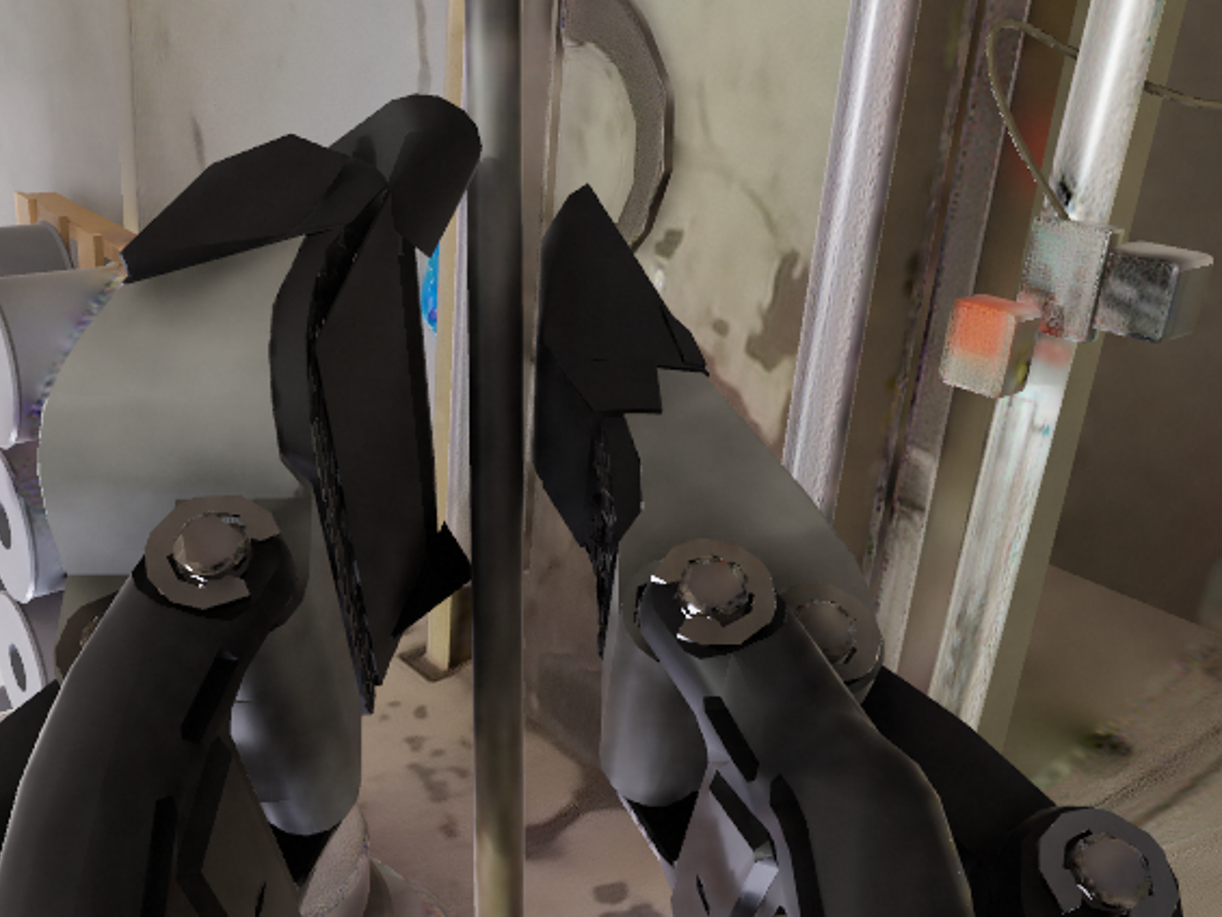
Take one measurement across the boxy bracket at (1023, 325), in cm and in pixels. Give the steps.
Actual span ≈ 6.6 cm
Opposite edges: (1007, 395), (1051, 214)
Apparent span = sqrt((1051 - 1007)^2 + (395 - 214)^2) = 186 px
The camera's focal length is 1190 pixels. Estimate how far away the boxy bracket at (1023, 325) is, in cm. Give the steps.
Depth = focal length * actual span / apparent span = 1190 * 6.6 / 186 = 42.2 cm
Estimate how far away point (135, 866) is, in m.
0.07
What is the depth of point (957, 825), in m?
0.09
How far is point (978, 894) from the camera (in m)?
0.08
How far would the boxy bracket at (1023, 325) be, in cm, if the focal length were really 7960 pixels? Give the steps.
Depth = focal length * actual span / apparent span = 7960 * 6.6 / 186 = 282.5 cm
